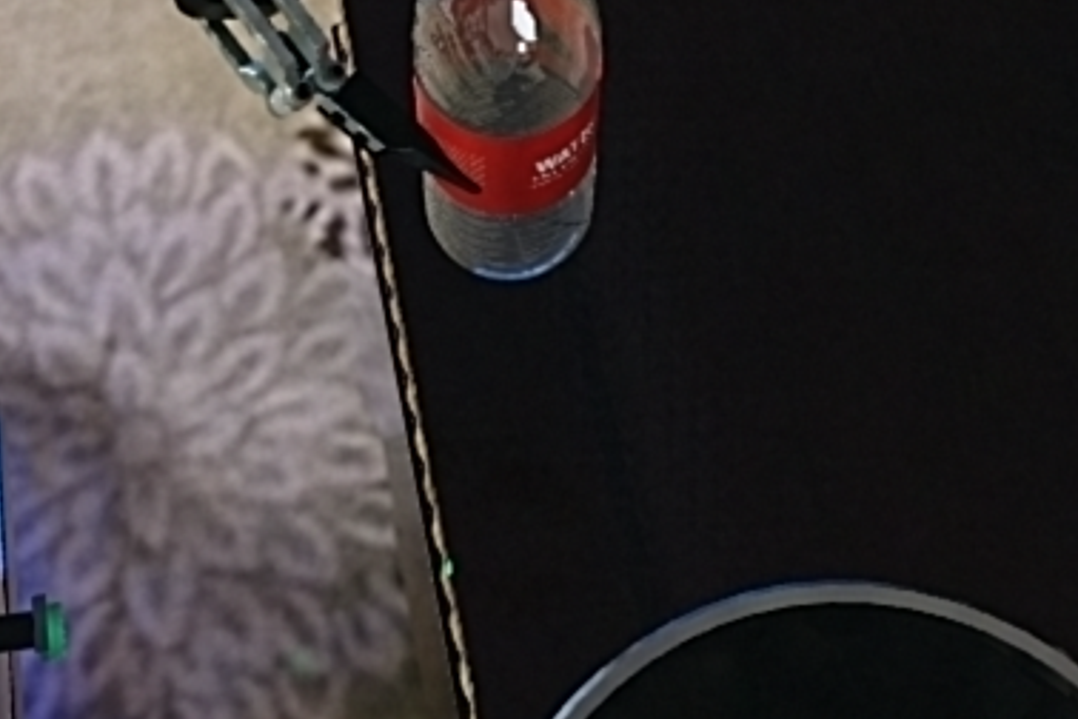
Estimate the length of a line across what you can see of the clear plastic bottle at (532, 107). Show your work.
Actual span ≈ 6.0 cm
Opposite edges: (416, 113), (598, 104)
Span in pixels = √((598 − 416)² + (113 − 104)²) = 182 px
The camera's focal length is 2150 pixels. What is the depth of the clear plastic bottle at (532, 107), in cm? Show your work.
Distance from the camera = focal length × actual span / span in pixels = 2150 × 6.0 / 182 = 70.9 cm
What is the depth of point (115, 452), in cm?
176.4
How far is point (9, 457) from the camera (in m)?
1.759
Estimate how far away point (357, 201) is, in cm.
188.5
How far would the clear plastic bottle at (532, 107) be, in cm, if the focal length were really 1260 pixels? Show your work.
Distance from the camera = focal length × actual span / span in pixels = 1260 × 6.0 / 182 = 41.5 cm
